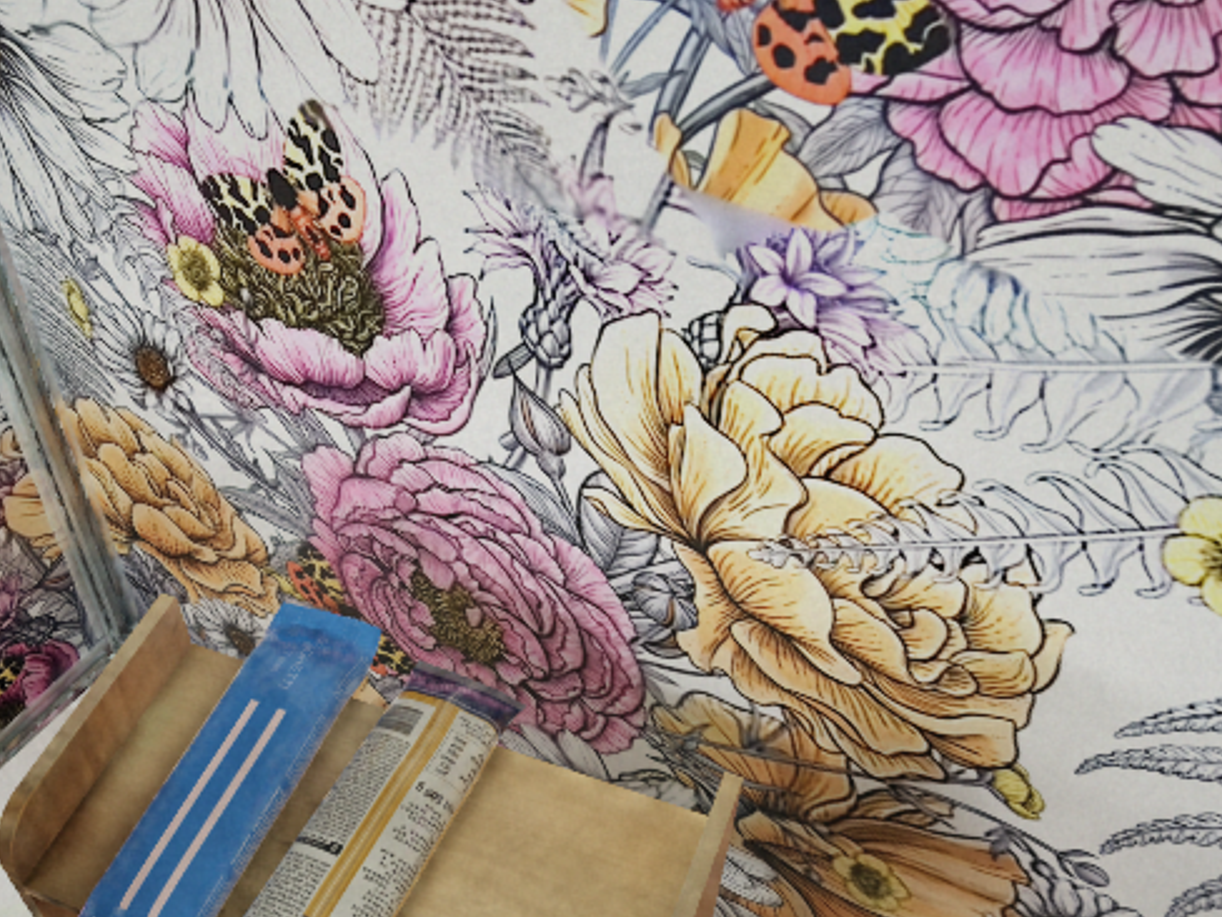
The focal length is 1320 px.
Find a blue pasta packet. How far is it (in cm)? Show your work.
Pixel: (219, 772)
Endpoints: (175, 766), (272, 826)
Size in pixels = sqrt((272 - 175)^2 + (826 - 766)^2) = 114 px
Actual size ≈ 7.2 cm
Distance = focal length * actual size / size in pixels = 1320 * 7.2 / 114 = 83.4 cm
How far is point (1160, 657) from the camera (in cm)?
68.8
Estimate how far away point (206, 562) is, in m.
1.325
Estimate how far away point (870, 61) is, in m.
0.585
